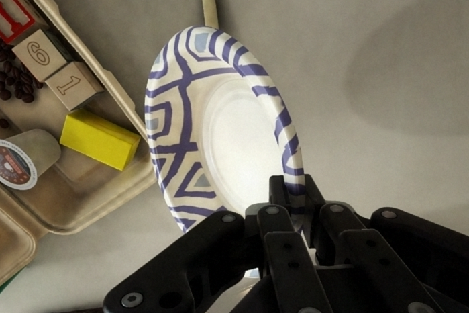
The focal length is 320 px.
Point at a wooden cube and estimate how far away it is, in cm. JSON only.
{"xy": [46, 50], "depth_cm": 26.4}
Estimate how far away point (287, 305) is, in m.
0.075
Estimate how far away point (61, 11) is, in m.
0.281
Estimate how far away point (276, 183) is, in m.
0.153
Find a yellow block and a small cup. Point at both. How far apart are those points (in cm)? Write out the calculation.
Yellow block: at (119, 145), depth: about 29.8 cm
Small cup: at (6, 164), depth: about 28.8 cm
Difference across the image: about 9.8 cm
Depth difference = 29.8 - 28.8 = 1.0 cm
Straight-line distance = sqrt(difference across the image^2 + depth difference^2) = sqrt(9.8^2 + 1.0^2) = 9.9 cm
